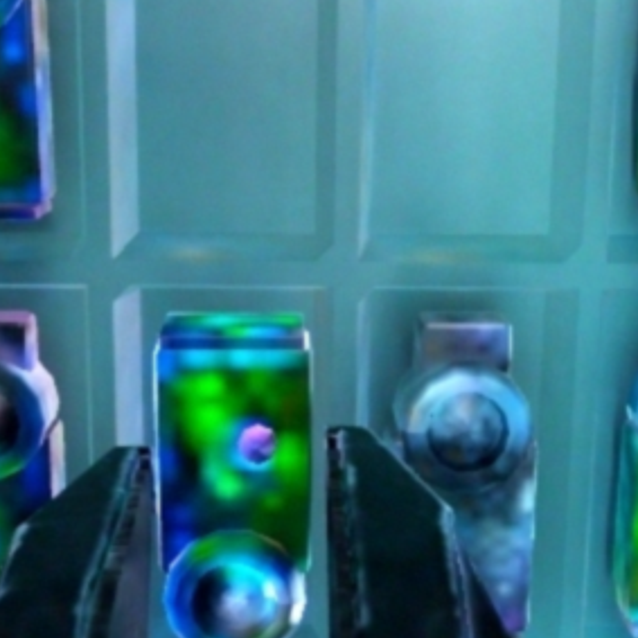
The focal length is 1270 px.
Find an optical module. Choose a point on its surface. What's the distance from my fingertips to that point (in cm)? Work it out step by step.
Where the fingertips would meet: pixel (235, 445), depth: about 11.0 cm
Optical module: pixel (251, 465), depth: about 10.5 cm
Forward = object depth - fingertip depth = 10.5 - 11.0 = -0.5 cm
Right of the fingertips: about 0.1 cm
Down from the fingertips: about 0.1 cm
Distance = sqrt(forward^2 + right^2 + down^2) = sqrt((-0.5)^2 + 0.1^2 + 0.1^2) = 0.5 cm
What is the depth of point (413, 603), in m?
0.08
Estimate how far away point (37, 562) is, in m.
0.08
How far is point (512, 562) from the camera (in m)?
0.13
